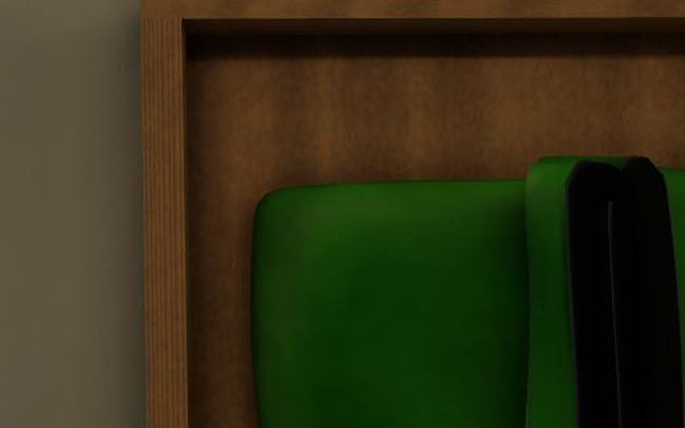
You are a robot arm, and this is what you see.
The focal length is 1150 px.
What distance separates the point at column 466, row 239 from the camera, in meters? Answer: 0.239
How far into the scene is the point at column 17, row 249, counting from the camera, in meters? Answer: 0.247
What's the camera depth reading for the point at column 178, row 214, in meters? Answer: 0.226
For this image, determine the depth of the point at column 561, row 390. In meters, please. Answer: 0.212
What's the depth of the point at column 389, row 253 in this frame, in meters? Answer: 0.237
